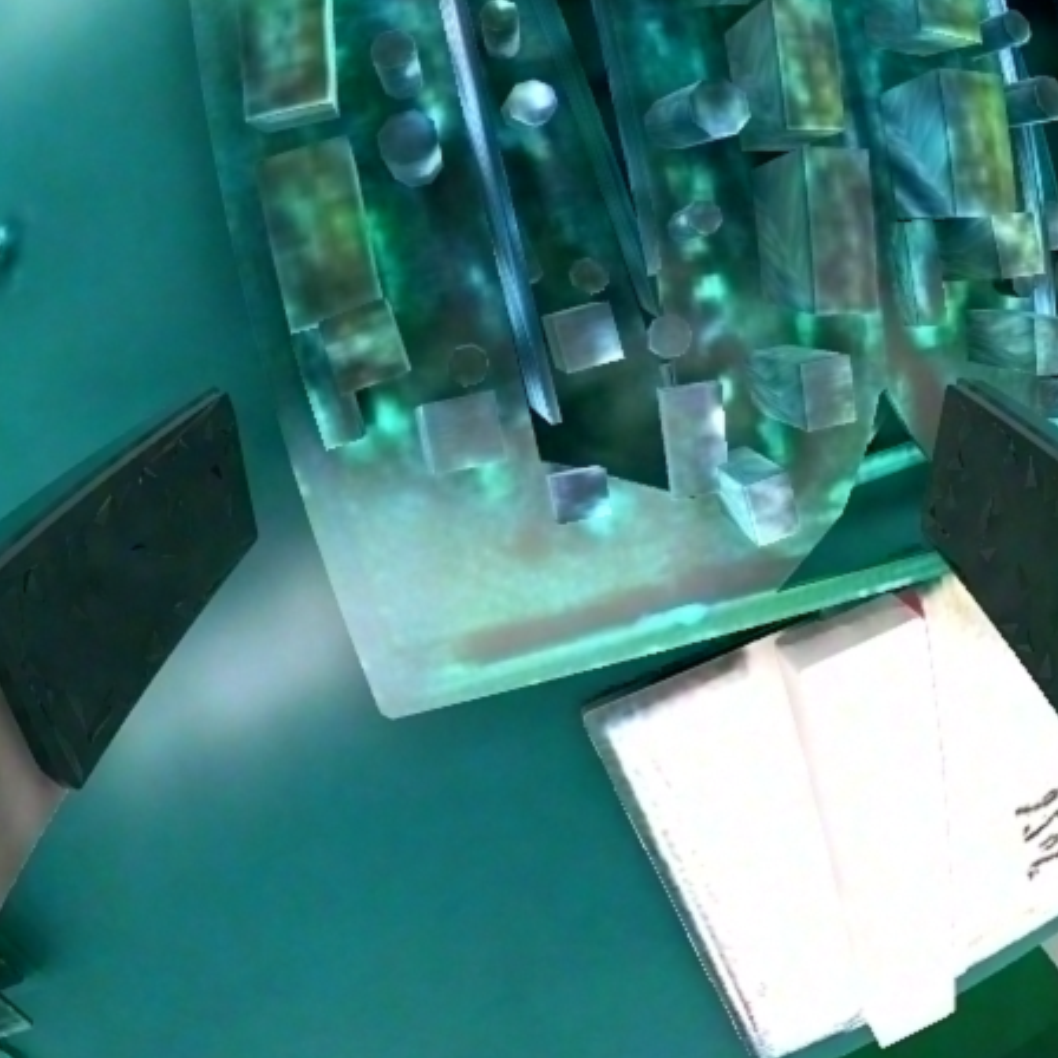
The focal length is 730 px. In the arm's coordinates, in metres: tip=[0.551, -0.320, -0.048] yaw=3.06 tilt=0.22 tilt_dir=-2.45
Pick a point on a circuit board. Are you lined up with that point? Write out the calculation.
Circuit board: pixel (879, 41)
Where the gripper would land: (562, 418)
Offset right in the image ~ 0.044 m
Offset up in the image ~ 0.063 m
Image right, in the arm's axes = (cos(yaw), sin(yaw)) = (cos(3.06), sin(3.06)) = (-0.997, 0.082)
Image up, in the arm's axes = (-sin(yaw), cos(yaw)) = (-0.082, -0.997)
Move = offset right * image right + offset up * image up = 0.044 * (-0.997, 0.082) + 0.063 * (-0.082, -0.997) = (-0.049, -0.059) m
Target = tip + move = (0.551, -0.320) + (-0.049, -0.059) = (0.502, -0.379) m
Distance to move = sqrt((-0.049)**2 + (-0.059)**2) = 0.077 m
Lined up (within 0.02 m)? 0.077 >= 0.02, so no
